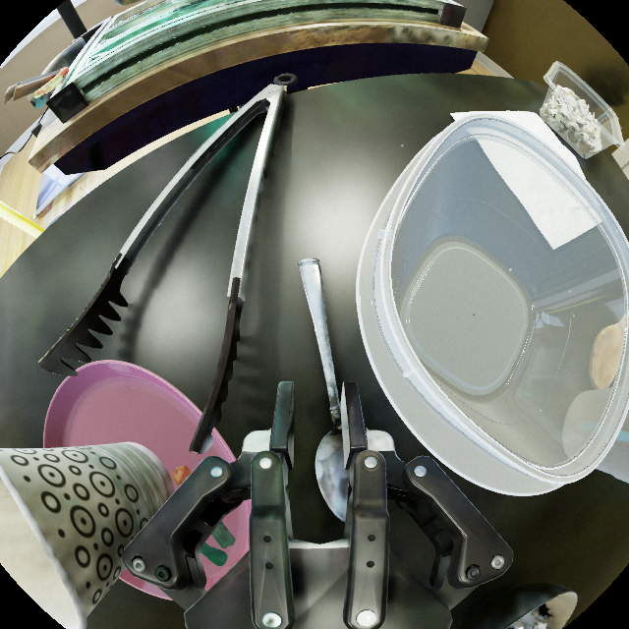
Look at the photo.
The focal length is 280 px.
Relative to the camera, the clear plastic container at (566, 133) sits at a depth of 20 centimeters.
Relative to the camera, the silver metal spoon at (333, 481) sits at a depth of 14 centimeters.
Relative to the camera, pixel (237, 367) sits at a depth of 16 centimeters.
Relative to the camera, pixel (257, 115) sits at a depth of 20 centimeters.
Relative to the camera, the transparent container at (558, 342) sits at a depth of 13 centimeters.
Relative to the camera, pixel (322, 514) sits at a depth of 14 centimeters.
